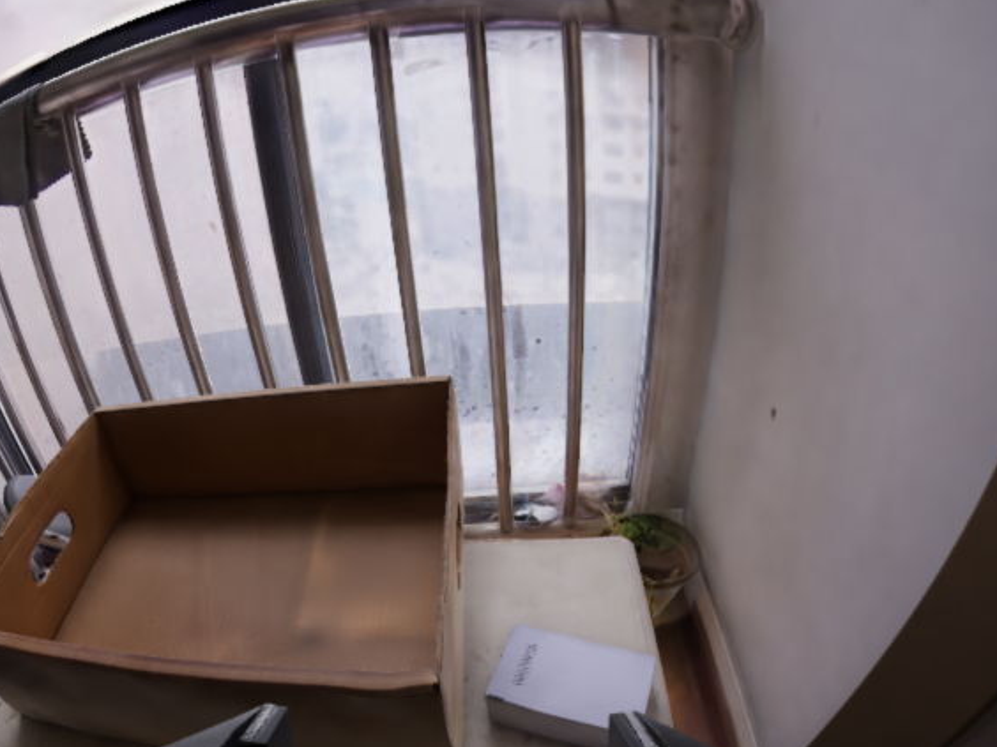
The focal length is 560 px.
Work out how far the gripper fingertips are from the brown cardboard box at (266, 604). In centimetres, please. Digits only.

30.2

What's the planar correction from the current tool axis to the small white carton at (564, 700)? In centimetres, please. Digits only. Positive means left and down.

(-5.7, 6.2)

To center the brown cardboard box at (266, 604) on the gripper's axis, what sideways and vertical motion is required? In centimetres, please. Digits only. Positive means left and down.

(15.0, 3.7)

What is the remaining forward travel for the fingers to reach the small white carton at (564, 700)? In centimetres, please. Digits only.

15.8

